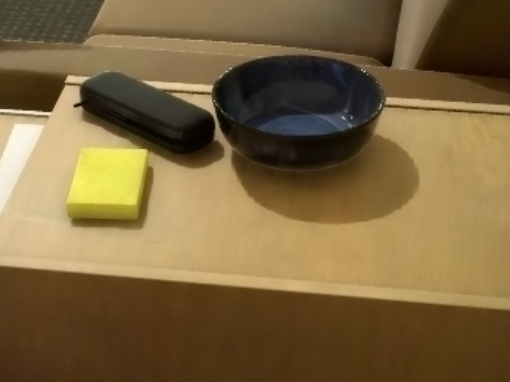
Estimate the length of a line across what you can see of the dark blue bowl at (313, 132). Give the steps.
Real size ≈ 17.3 cm
Opposite edges: (215, 112), (381, 112)
Apparent size = 381 - 215 = 166 px
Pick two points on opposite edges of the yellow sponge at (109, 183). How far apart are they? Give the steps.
Real size ≈ 7.4 cm
Opposite edges: (72, 182), (144, 184)
Apparent size = sqrt((144 - 72)^2 + (184 - 182)^2) = 72 px
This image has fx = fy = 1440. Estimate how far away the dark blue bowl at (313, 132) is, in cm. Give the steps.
Distance = focal length * real size / apparent size = 1440 * 17.3 / 166 = 150.1 cm
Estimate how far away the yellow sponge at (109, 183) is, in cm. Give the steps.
Distance = focal length * real size / apparent size = 1440 * 7.4 / 72 = 148.0 cm
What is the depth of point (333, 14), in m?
2.554
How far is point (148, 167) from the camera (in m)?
1.543
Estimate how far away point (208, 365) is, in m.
1.416
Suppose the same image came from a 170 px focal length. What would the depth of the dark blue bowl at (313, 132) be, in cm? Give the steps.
Distance = focal length * real size / apparent size = 170 * 17.3 / 166 = 17.7 cm
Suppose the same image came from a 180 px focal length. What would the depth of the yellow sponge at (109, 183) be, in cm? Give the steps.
Distance = focal length * real size / apparent size = 180 * 7.4 / 72 = 18.5 cm
